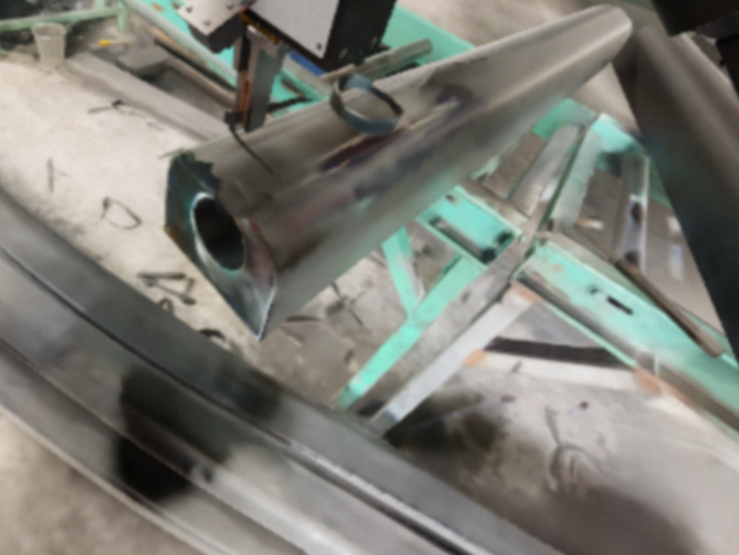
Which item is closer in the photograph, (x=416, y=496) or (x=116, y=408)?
(x=116, y=408)

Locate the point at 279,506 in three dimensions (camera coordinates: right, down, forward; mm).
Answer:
(-182, 390, 855)

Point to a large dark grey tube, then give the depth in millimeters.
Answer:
(270, 279), 329 millimeters

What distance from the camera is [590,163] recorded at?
0.936m

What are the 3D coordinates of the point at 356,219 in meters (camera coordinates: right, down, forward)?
(-0.018, -0.055, 0.377)

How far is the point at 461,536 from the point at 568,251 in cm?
61.3

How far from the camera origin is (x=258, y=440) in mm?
883

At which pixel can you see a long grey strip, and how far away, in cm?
[200, 121], 148.8 cm

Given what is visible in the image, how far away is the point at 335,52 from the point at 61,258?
3.230 feet

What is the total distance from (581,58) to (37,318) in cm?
121.4

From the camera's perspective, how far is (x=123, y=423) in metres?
0.815

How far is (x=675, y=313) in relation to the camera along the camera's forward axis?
64.3 centimetres

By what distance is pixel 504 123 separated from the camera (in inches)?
24.17

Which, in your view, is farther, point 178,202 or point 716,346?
point 716,346

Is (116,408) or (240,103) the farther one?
(116,408)

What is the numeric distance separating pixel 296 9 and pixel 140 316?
88.1cm

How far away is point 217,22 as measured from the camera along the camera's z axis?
0.190m

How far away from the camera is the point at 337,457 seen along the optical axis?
3.042 ft

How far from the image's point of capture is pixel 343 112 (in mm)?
366
